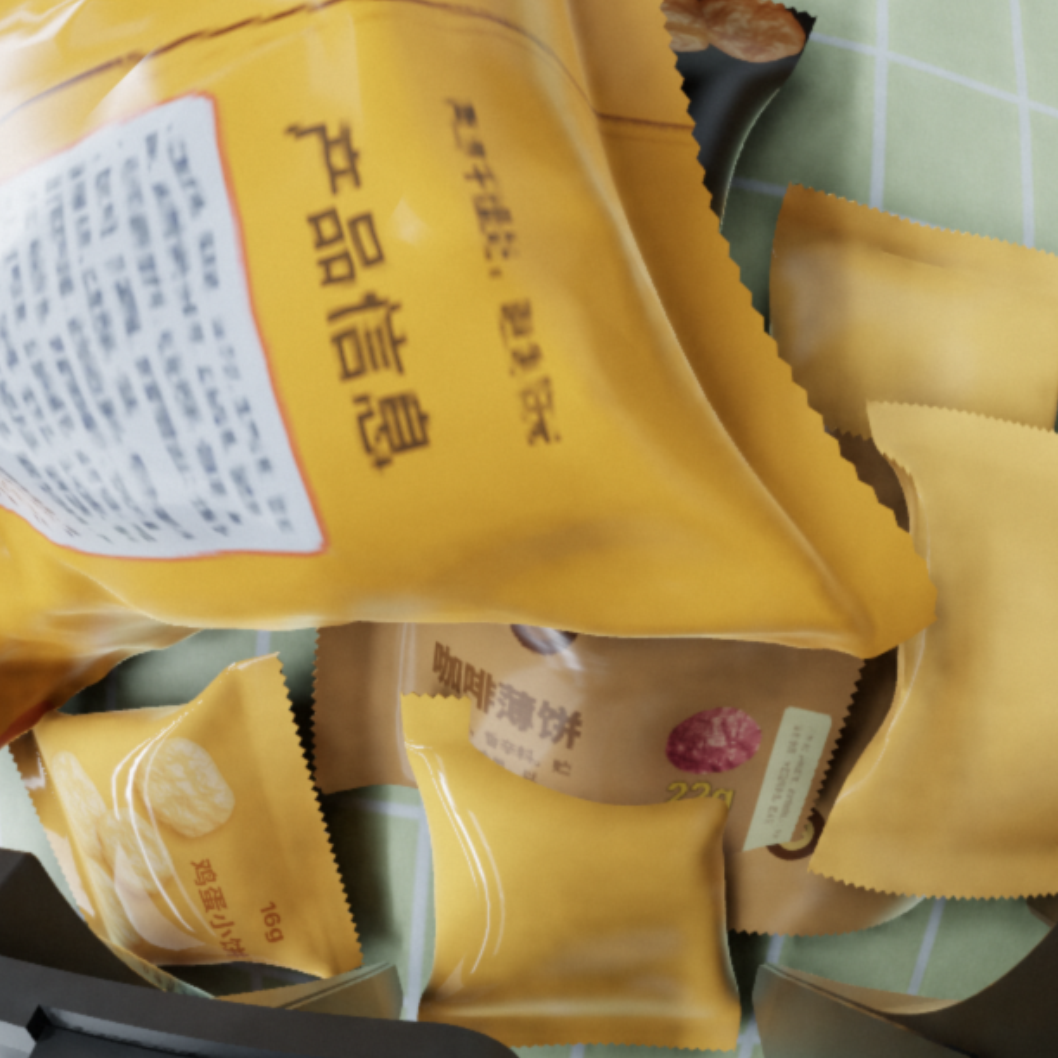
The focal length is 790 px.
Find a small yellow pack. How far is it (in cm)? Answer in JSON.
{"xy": [528, 929], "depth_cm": 13.6}
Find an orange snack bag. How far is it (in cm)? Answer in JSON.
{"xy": [415, 114], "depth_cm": 5.3}
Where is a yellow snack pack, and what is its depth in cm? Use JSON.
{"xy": [194, 870], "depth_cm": 13.6}
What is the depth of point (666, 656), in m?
0.12
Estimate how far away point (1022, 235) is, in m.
0.15
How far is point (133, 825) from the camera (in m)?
0.13
